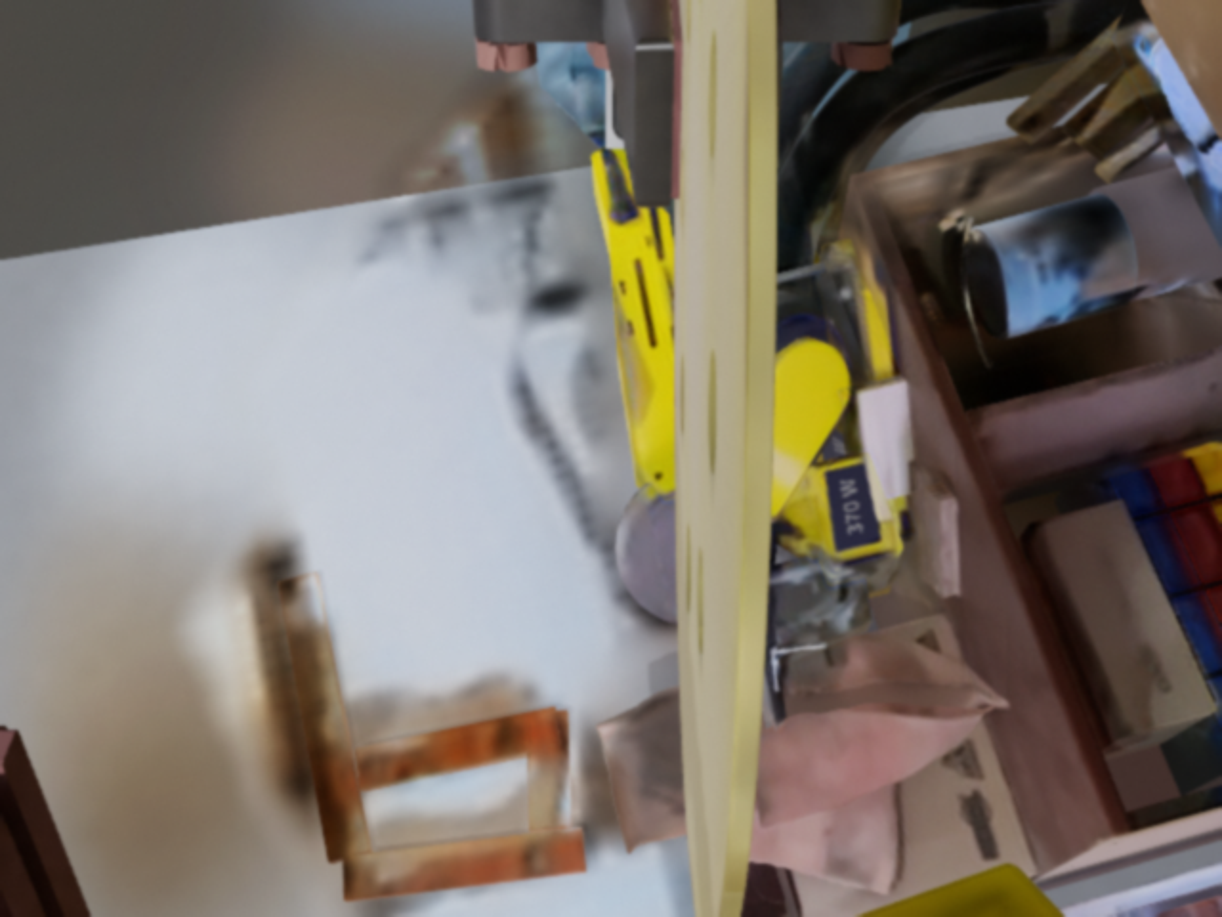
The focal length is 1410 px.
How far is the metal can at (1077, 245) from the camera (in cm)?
137.4
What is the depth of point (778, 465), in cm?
135.7
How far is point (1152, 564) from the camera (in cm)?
129.4
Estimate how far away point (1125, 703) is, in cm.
124.0
